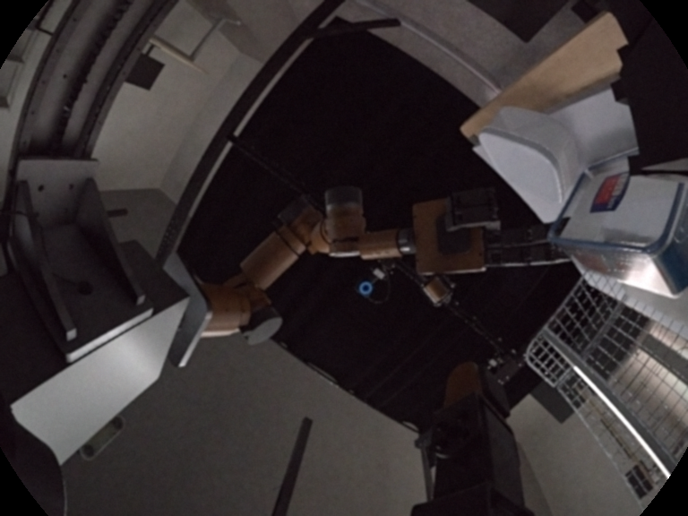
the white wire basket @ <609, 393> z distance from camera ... 181 mm.
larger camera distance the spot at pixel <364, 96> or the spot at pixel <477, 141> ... The spot at pixel <364, 96>.
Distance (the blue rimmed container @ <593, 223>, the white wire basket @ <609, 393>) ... 214 mm.
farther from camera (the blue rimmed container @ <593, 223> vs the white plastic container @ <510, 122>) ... The white plastic container.
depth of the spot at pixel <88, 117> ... 234 mm.
